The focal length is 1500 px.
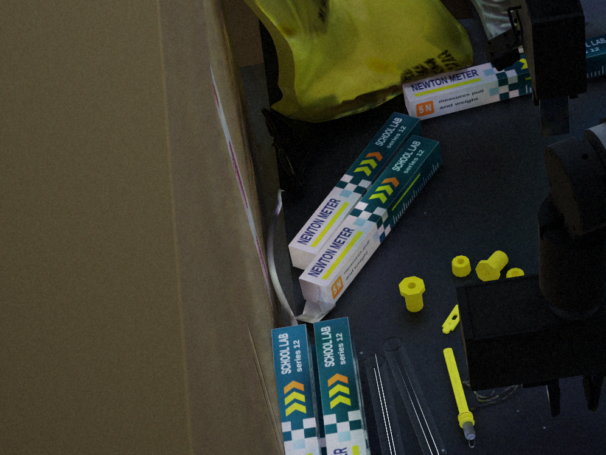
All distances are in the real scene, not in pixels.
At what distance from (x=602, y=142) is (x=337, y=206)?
24.67 inches

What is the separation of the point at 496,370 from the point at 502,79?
596 millimetres

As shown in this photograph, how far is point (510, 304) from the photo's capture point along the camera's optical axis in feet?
3.373

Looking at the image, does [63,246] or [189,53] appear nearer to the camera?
[63,246]

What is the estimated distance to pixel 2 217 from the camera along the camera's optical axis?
80.7 centimetres

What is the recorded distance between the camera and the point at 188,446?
674mm

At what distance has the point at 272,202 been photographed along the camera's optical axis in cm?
173.5

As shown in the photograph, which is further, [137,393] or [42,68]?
[42,68]

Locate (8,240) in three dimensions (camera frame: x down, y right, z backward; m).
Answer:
(0.007, -0.156, -0.793)

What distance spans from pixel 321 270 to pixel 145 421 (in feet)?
2.459

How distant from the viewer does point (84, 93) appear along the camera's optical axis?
87.4cm

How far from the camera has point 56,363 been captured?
2.374 feet

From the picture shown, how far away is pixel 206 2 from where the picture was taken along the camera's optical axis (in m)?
1.376

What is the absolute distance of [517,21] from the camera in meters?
1.333

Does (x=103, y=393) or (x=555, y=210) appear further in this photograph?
(x=555, y=210)

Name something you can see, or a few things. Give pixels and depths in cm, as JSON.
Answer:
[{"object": "yellow rod", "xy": [468, 426], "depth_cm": 129.4}, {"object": "box", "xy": [345, 383], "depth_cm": 128.9}, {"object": "clear plastic tube", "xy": [377, 369], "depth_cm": 134.6}, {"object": "yellow end plug", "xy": [410, 284], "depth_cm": 140.8}]

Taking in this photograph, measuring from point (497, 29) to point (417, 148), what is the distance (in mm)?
207

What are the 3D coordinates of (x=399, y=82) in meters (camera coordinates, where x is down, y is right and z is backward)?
(-0.155, 0.103, -1.605)
